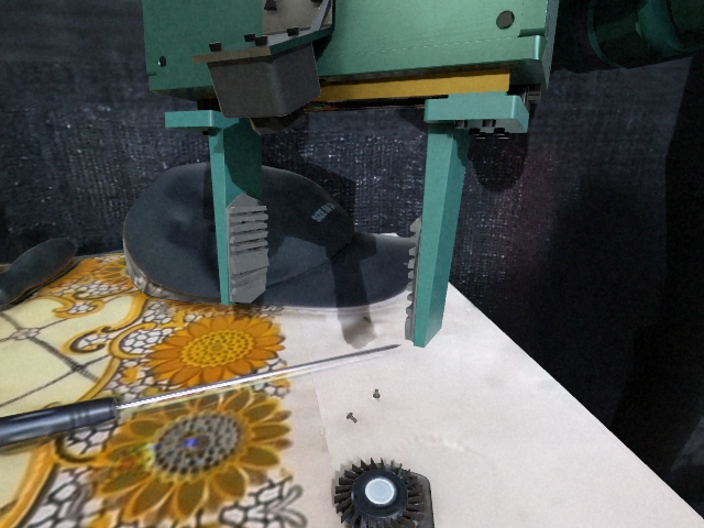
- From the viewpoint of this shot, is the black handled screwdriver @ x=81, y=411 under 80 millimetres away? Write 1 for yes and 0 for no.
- 0
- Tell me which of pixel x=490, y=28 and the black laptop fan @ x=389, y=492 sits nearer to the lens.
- pixel x=490, y=28
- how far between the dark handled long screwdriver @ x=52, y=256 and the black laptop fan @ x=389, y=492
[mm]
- 342 millimetres
